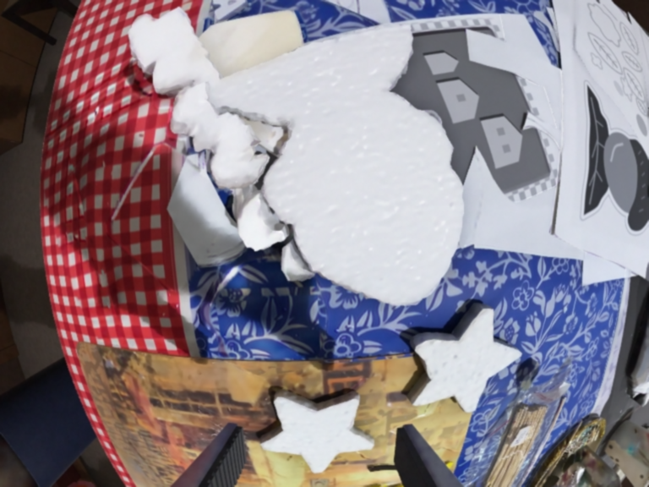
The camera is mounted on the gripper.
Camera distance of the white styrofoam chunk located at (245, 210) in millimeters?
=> approx. 130 millimetres
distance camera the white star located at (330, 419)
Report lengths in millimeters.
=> approx. 157 millimetres
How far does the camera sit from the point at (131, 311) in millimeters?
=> approx. 160 millimetres
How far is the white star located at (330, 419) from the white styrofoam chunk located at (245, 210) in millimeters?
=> approx. 137 millimetres
